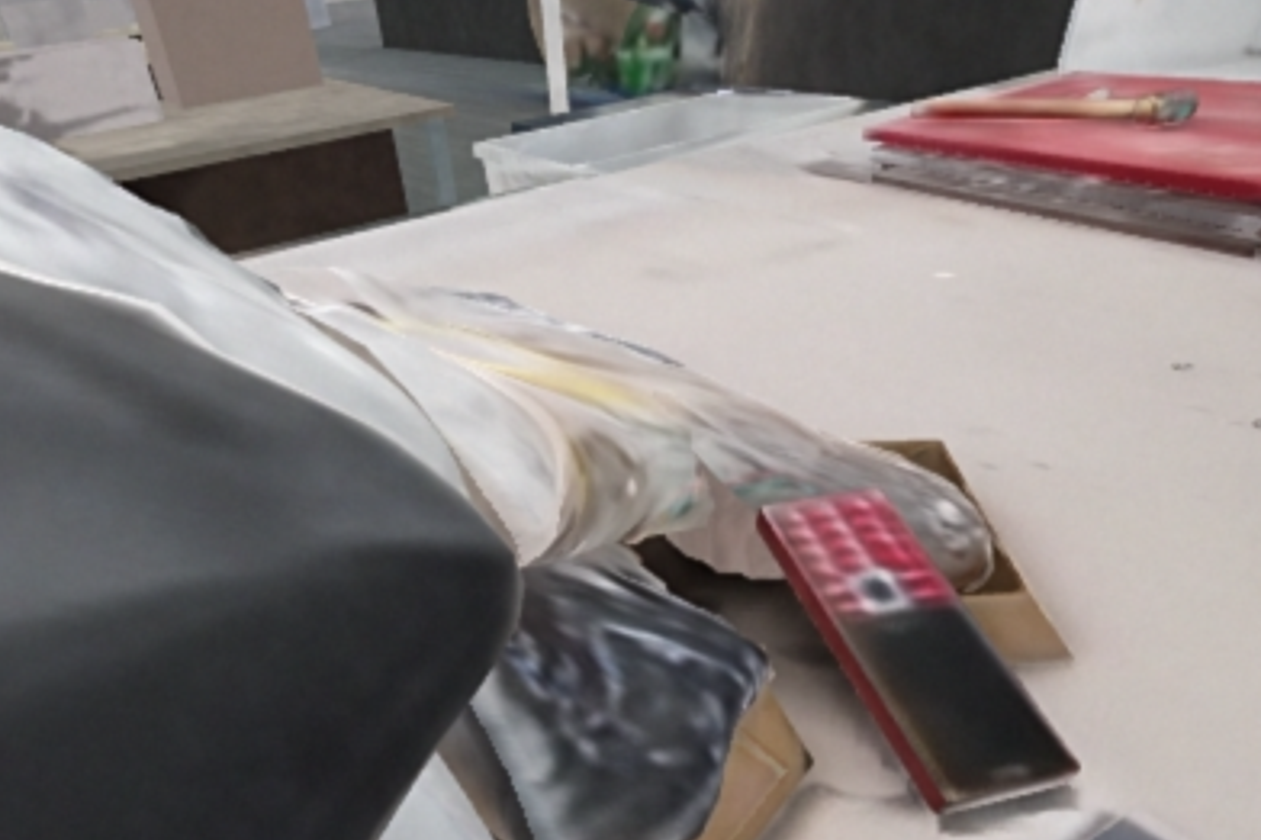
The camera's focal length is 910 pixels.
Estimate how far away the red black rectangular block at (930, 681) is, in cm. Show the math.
True span ≈ 13.8 cm
Edge pixels: (799, 499), (1013, 797)
Span in the image = √((1013 - 799)² + (797 - 499)²) = 367 px
Distance from the camera = focal length × true span / span in the image = 910 × 13.8 / 367 = 34.2 cm
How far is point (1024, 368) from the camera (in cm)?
60.7
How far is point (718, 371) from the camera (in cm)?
65.3
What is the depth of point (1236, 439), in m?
0.507
